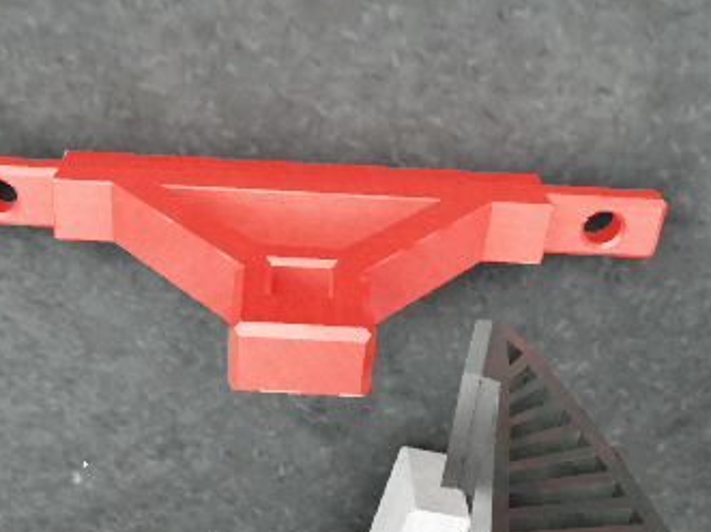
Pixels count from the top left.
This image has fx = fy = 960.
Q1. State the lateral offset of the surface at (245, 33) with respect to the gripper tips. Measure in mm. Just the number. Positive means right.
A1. -13

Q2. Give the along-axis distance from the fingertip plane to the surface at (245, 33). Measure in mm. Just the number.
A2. 44

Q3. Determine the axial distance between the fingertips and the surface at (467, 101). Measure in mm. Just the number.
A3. 44

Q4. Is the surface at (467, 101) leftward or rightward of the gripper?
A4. right

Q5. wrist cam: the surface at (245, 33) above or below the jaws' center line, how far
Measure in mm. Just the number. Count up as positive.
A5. +28

